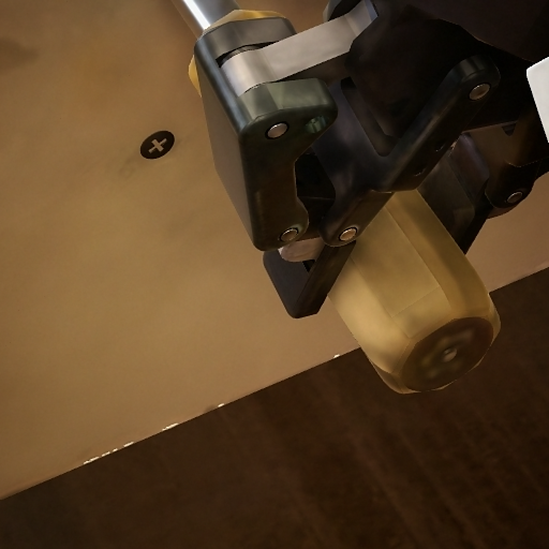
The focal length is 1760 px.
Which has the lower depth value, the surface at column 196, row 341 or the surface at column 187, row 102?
the surface at column 187, row 102
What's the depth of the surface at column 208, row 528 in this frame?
1.36 meters
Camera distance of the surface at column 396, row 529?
1.36 meters
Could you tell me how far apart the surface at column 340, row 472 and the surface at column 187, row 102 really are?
0.82 meters
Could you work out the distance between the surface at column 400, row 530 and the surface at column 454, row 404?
0.13 meters
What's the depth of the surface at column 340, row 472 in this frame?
1.39 meters
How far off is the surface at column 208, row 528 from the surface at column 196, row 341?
0.68 meters
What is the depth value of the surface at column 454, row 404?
1.43 meters
